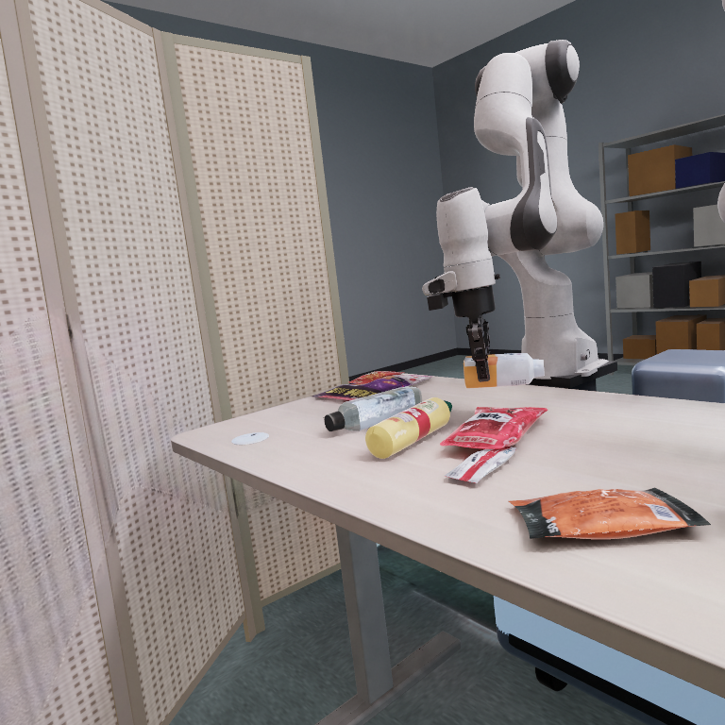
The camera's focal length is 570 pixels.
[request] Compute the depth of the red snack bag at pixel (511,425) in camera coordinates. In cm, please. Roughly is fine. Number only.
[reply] 91
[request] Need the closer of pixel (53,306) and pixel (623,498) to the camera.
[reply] pixel (623,498)
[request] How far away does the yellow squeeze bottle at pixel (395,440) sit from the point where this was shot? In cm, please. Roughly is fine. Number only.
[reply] 91
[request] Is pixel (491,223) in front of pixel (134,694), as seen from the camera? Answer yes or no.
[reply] yes
